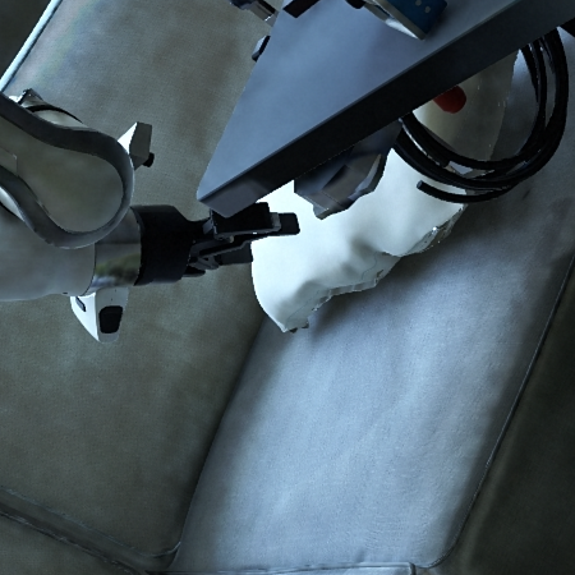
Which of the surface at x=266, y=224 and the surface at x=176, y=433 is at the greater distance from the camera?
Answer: the surface at x=176, y=433
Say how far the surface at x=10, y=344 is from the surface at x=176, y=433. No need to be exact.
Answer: 0.2 m
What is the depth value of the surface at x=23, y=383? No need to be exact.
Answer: 1.7 m
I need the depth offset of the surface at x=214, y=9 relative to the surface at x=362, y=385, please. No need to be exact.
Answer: 0.5 m
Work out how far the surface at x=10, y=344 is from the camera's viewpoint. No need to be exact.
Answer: 1.7 m
